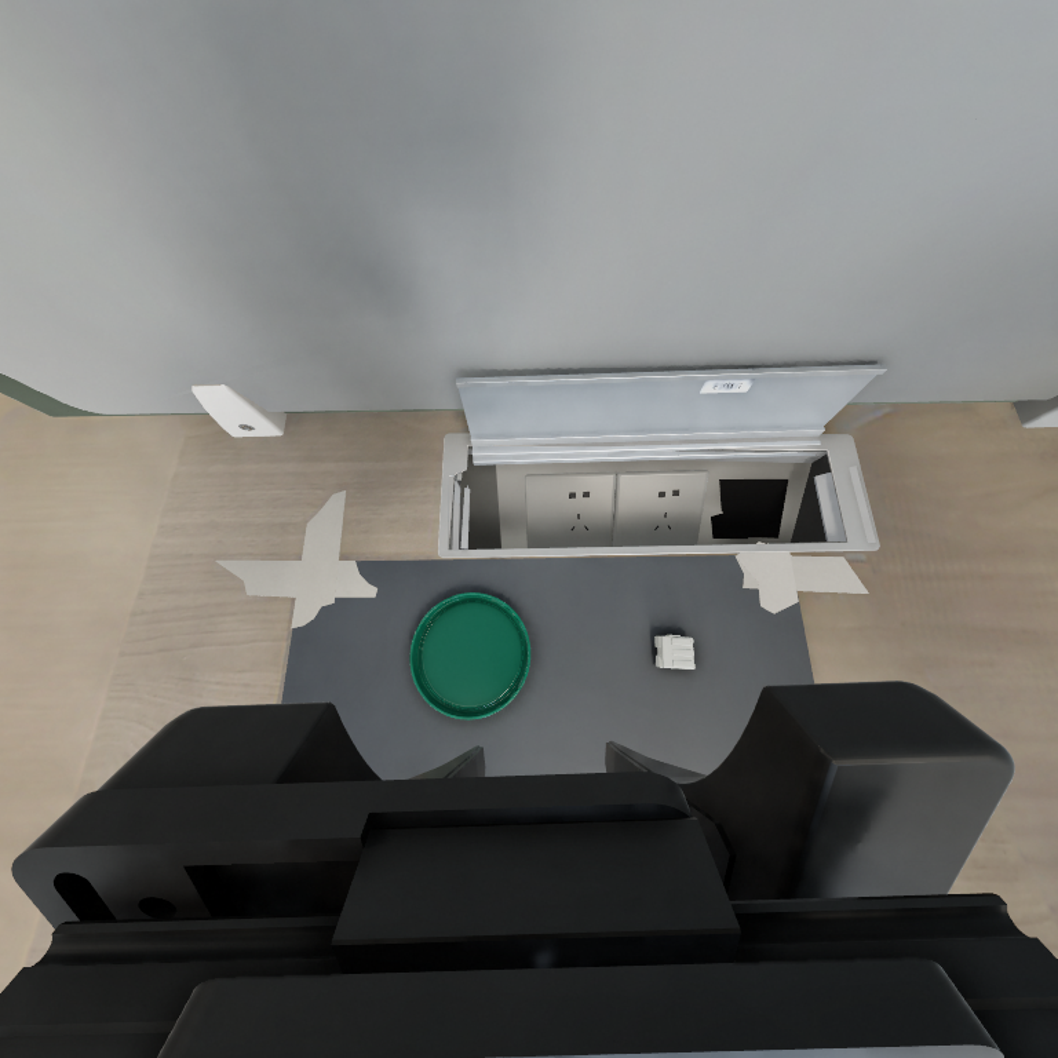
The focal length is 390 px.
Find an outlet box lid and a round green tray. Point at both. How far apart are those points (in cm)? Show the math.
Outlet box lid: pixel (816, 398), depth: about 30.8 cm
Round green tray: pixel (475, 628), depth: about 30.6 cm
Gap in the image plane: about 32.1 cm
Depth gap = 30.8 - 30.6 = 0.2 cm
Straight-line distance = sqrt(gap in the image plane^2 + depth gap^2) = sqrt(32.1^2 + 0.2^2) = 32.1 cm
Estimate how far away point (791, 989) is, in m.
0.024
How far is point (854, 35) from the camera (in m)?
0.129
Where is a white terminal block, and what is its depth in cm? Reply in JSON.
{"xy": [677, 656], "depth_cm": 28.9}
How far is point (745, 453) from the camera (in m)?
0.347
